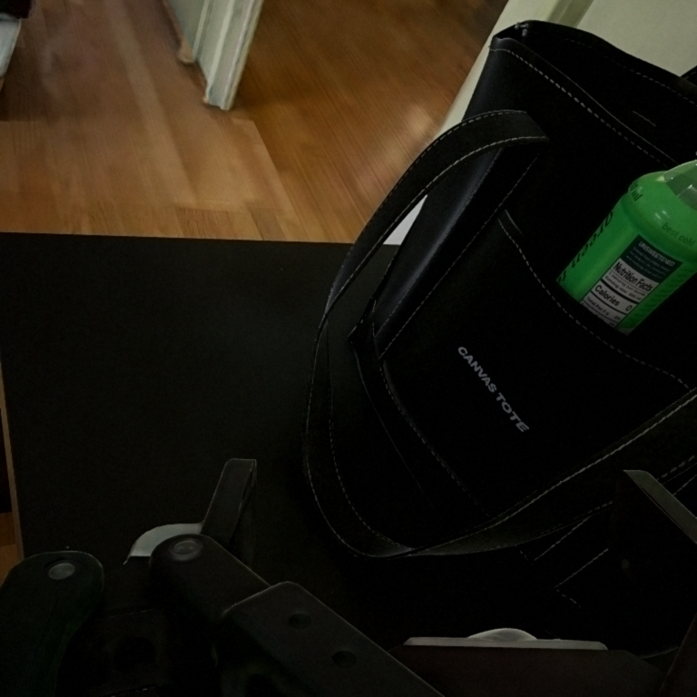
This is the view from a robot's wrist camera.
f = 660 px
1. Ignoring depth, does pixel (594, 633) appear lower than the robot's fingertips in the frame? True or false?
True.
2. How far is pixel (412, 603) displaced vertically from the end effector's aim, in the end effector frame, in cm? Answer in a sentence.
Looking through the wrist camera, the vertical separation between the gripper's forward line and pixel (412, 603) is 23.5 cm down.
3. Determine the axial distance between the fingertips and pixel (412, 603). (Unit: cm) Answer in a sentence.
Ignoring sideways offset, pixel (412, 603) is ahead of the fingertips along the gripper's axis by 26.9 cm.
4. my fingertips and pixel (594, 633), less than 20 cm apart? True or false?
false
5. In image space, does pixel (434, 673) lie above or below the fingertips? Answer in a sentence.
In the photo, pixel (434, 673) is below the fingertips.
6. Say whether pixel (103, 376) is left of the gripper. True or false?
true
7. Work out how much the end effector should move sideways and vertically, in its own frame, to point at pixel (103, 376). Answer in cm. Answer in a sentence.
Aligning the claw with pixel (103, 376) in the gripper's own frame takes 20.1 cm left and 7.6 cm down.
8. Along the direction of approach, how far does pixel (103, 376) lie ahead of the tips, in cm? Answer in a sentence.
Projected onto the approach axis, the distance from the fingertips to pixel (103, 376) comes to 34.2 cm.
